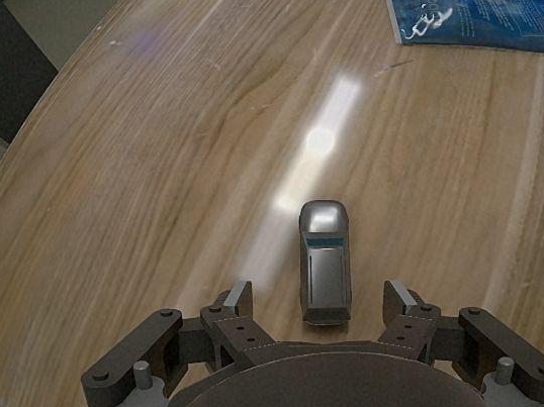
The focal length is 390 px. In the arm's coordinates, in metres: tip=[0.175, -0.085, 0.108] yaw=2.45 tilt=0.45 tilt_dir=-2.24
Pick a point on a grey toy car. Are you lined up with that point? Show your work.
Grey toy car: at (322, 218)
Going straight down, the gripper lands at: (317, 303)
Error right in the picture ≈ 0.003 m
Error up in the picture ≈ 0.050 m
Picture right, in the arm's axes = (cos(yaw), sin(yaw)) = (cos(2.45), sin(2.45)) = (-0.770, 0.638)
Picture up, in the arm's axes = (-sin(yaw), cos(yaw)) = (-0.638, -0.770)
Move = error right · picture right + error up · picture up = 0.003 · (-0.770, 0.638) + 0.050 · (-0.638, -0.770) = (-0.034, -0.037) m
New position = tip + move = (0.175, -0.085) + (-0.034, -0.037) = (0.141, -0.122) m
Distance to move = √((-0.034)² + (-0.037)²) = 0.050 m
Lined up (within 0.02 m)? 0.050 ≥ 0.02, so no
